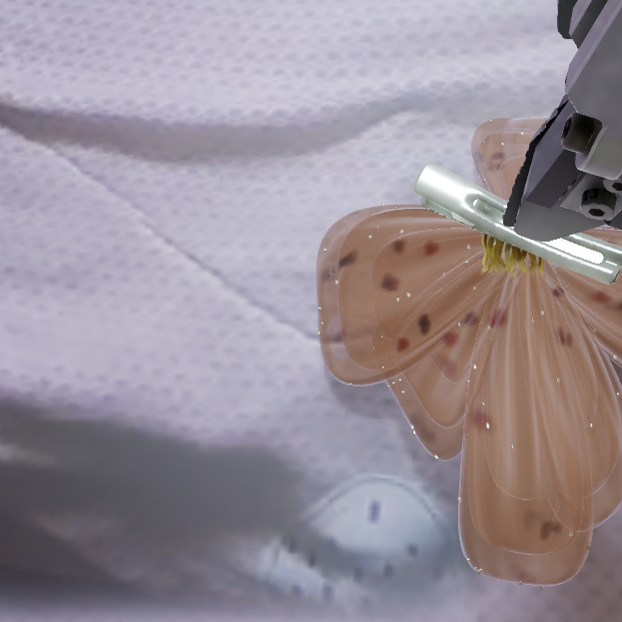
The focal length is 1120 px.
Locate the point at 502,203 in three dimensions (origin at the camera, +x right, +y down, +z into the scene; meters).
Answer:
(0.044, -0.025, 0.258)

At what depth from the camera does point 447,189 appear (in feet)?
0.855

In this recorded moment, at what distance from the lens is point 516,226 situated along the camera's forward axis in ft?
0.734

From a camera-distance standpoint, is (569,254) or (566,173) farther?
(569,254)

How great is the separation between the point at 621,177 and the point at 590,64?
0.86 inches

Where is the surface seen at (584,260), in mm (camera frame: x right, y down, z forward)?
(61, -11, 248)

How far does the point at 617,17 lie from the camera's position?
5.26 inches

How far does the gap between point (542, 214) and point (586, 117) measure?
5.6 cm

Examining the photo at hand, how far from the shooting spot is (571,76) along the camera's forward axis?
146 millimetres

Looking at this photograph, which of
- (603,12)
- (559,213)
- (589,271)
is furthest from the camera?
(589,271)

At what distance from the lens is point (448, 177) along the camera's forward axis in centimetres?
26.2

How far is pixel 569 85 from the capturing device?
0.481ft

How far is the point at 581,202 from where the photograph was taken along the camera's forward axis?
0.186 m

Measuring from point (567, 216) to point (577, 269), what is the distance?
43 mm

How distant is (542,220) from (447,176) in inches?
2.00

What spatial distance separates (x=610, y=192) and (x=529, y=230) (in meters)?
0.041

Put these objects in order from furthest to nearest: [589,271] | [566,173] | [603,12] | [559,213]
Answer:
1. [589,271]
2. [559,213]
3. [566,173]
4. [603,12]

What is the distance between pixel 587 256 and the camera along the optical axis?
0.821ft

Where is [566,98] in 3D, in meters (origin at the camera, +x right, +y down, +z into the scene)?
(0.042, -0.035, 0.184)

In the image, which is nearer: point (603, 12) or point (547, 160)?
point (603, 12)

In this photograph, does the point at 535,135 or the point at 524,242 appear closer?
the point at 535,135

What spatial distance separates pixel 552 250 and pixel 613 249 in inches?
0.52

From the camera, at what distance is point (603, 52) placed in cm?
13.9
